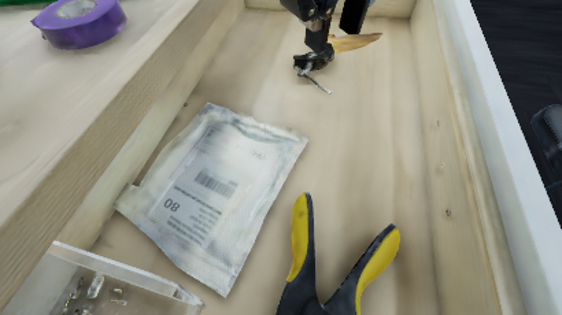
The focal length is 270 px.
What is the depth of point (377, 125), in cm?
34.7
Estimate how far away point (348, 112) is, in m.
0.364
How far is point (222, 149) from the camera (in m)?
0.323
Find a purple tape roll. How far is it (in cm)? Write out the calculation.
Location: (100, 8)
Edge pixels: (43, 39), (119, 2)
Size in pixels = √((119 - 43)² + (39 - 2)²) = 85 px
Physical size ≈ 7.9 cm
Distance = focal length × physical size / size in pixels = 270 × 7.9 / 85 = 25.1 cm
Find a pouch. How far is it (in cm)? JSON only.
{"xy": [226, 207], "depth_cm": 27.9}
